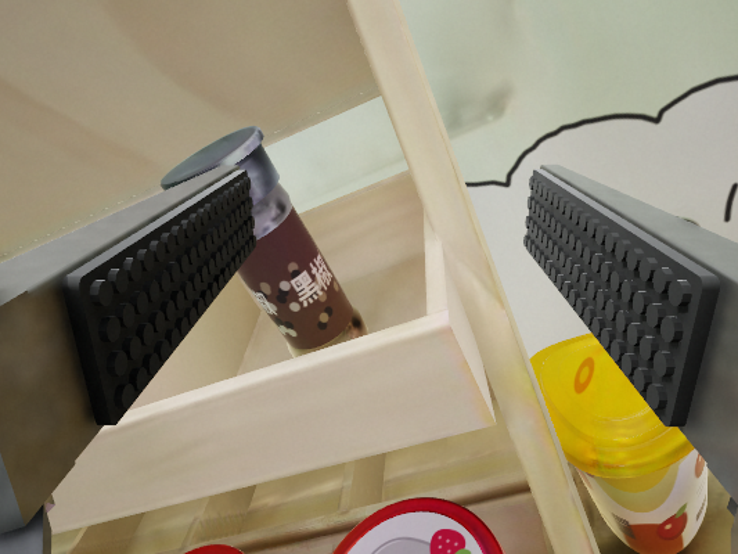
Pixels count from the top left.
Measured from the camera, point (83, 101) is 9 in away.
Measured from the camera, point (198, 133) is 10 in away.
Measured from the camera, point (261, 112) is 10 in away.
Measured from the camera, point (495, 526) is 12 in away.
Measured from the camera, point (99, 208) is 12 in away.
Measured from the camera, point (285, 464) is 8 in away.
